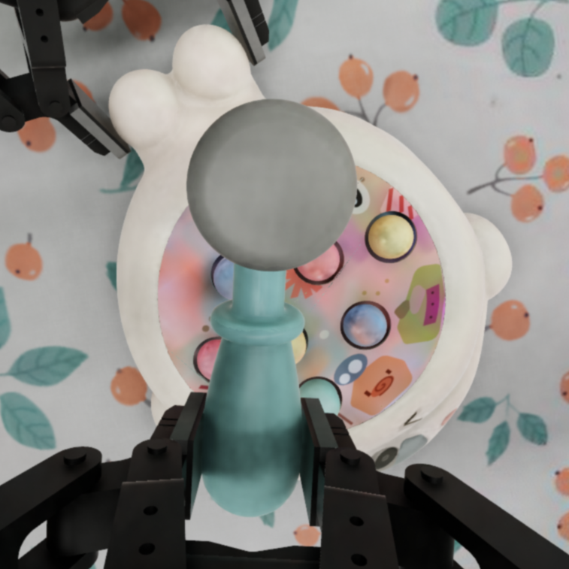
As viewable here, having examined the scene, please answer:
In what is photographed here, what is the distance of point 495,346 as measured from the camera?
0.28 m

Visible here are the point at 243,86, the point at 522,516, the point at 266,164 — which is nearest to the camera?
the point at 266,164

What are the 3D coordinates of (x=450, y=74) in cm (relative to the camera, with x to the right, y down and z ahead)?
(9.6, -12.2, 23.7)

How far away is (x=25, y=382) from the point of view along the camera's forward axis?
262mm

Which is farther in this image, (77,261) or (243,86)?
(77,261)

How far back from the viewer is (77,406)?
0.877ft

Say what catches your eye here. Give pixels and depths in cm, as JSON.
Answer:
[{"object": "light blue toy hammer", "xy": [267, 183], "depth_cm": 8.0}]

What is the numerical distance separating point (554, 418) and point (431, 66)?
9.32 inches

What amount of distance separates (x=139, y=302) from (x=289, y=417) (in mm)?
113

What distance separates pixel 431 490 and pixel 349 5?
240 millimetres

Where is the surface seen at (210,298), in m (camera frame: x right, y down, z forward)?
(-0.038, 0.007, 0.206)

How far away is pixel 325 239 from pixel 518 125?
223 millimetres

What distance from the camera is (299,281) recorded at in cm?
20.7

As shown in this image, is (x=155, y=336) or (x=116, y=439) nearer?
(x=155, y=336)

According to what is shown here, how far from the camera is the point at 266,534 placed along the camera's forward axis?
0.29 meters

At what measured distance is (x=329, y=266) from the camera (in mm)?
199

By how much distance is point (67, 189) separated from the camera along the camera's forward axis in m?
0.24

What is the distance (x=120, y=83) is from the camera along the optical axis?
175 millimetres
